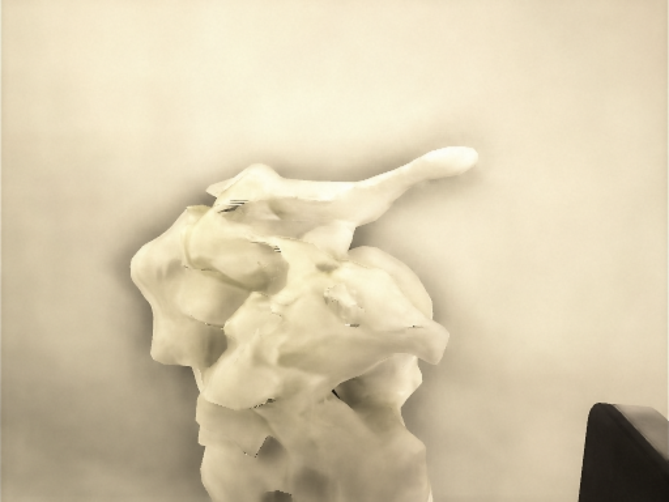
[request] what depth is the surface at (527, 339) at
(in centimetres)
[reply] Roughly 13.1 centimetres.
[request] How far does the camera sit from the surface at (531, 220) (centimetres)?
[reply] I'd estimate 12.1 centimetres.
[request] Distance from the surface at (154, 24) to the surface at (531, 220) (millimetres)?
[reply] They're about 71 millimetres apart.
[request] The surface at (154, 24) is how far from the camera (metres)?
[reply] I'd estimate 0.107 metres.
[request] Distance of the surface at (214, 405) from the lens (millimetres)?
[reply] The depth is 103 millimetres.
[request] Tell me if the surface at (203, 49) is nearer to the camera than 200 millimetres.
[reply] Yep.
